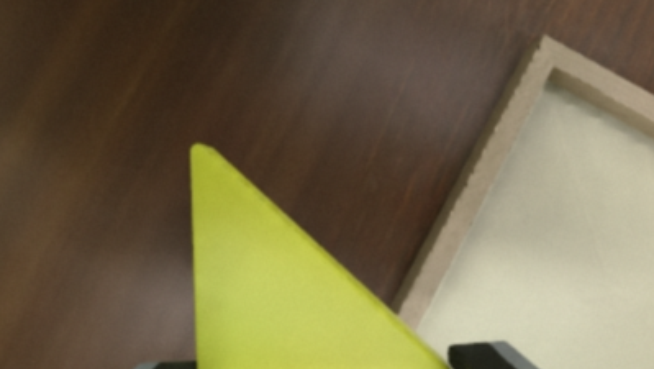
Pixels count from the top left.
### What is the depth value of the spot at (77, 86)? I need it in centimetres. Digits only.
13.3

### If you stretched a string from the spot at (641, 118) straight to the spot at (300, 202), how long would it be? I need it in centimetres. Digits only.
14.7

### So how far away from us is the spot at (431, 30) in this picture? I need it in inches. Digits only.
5.2

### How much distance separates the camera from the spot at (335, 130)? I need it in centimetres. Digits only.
13.0

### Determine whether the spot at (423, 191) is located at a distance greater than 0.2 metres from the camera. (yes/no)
No

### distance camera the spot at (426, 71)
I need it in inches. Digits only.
5.2

